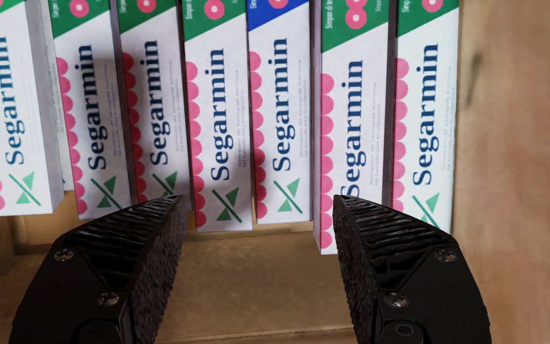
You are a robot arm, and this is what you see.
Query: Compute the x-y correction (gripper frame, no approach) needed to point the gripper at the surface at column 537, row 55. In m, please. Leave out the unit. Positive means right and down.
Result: 0.136, -0.024
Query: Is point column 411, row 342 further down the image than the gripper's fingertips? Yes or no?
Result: Yes
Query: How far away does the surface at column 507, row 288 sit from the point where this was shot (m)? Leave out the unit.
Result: 0.352
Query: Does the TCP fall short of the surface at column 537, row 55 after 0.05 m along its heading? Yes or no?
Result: Yes
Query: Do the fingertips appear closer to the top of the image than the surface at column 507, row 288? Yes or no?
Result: Yes
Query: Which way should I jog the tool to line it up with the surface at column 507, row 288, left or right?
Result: right
